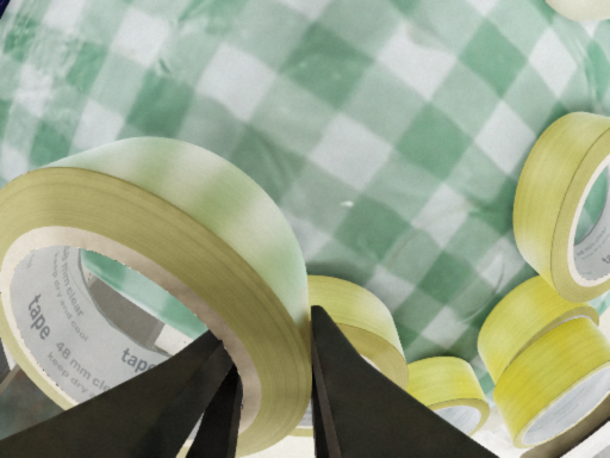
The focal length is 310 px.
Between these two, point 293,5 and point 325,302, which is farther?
point 325,302

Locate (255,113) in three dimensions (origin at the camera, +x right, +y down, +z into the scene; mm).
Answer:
(-23, -54, 136)

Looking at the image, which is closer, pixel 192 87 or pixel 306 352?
pixel 306 352

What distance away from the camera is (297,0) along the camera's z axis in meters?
0.113

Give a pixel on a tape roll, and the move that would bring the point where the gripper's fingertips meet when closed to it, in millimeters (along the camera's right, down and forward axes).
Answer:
(559, 384), offset (143, 55, 24)

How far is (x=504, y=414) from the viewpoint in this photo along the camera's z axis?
0.141 meters

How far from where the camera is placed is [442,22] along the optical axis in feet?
0.373

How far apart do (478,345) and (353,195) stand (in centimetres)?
15.2

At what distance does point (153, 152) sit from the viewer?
0.067 meters

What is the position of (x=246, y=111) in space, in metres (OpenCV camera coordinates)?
(-0.028, -0.055, 0.136)

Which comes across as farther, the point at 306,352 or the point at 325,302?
the point at 325,302

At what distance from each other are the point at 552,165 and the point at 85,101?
0.249 meters

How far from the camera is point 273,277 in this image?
61 millimetres

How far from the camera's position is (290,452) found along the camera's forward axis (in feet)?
3.548

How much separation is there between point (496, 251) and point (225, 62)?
182mm

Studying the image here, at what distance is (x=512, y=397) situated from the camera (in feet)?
0.445

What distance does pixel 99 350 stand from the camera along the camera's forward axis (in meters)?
0.100

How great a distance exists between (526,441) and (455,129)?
0.202 m
